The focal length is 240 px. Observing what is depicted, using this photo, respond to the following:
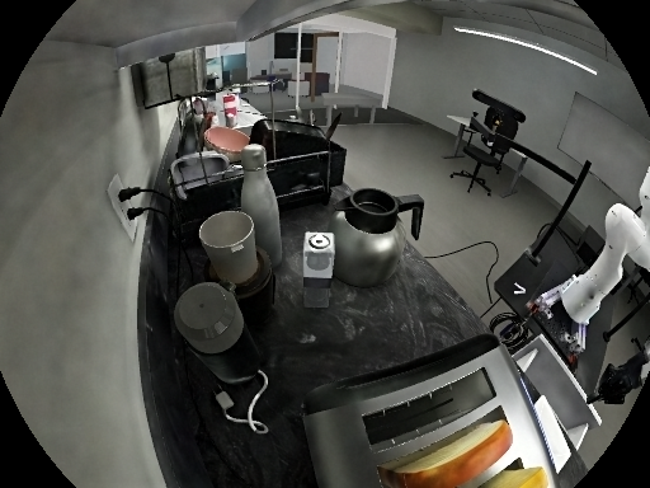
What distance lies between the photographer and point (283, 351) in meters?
0.38

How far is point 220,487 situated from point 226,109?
161.5cm

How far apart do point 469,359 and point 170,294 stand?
0.54 meters

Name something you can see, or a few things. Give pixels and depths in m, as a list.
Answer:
- black coffee grinder [243, 369]: 0.298 m
- silver coffee pot [366, 235]: 0.421 m
- canister lid [201, 317]: 0.232 m
- black tray [287, 144]: 0.515 m
- white power plug [225, 402]: 0.291 m
- black dish rack [217, 193]: 0.500 m

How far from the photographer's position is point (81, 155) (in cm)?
19.1

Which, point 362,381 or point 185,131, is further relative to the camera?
point 185,131

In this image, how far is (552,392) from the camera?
36.8 centimetres

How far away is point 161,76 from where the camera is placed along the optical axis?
0.42 m

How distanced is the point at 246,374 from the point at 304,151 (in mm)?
486

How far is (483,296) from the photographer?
4.963 feet

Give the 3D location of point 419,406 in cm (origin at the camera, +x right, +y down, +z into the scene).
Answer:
(14.0, 23.9, 28.0)

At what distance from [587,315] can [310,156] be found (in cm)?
100.8

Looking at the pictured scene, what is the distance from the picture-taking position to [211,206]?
51.2 cm

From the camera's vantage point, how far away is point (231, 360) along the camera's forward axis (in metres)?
0.27

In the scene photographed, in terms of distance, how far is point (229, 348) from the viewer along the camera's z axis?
9.92 inches

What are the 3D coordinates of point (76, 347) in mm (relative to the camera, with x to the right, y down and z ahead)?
(-237, 99, 124)

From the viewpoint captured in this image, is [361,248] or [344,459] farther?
[361,248]

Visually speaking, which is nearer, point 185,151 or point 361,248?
point 361,248
